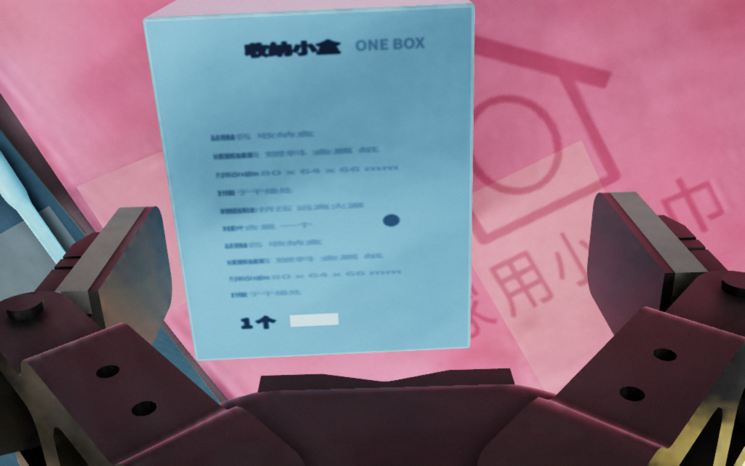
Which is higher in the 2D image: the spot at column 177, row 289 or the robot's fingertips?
The robot's fingertips are higher in the 2D image.
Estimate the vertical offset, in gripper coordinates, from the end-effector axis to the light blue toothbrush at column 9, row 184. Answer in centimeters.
Move the gripper 2.2 centimeters down.
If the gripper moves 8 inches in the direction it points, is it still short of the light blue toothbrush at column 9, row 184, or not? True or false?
false
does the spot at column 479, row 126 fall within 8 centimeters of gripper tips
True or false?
false
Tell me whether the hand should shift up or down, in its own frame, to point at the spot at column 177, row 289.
Shift down.
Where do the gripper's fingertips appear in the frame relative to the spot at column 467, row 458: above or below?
In the frame, the gripper's fingertips are above the spot at column 467, row 458.
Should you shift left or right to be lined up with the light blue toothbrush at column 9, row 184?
Easy: left.
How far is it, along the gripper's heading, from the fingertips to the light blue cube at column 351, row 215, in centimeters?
2.1 centimeters or so.
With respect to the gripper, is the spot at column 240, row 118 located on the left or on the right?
Looks like left.
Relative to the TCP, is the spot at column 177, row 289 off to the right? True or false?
false
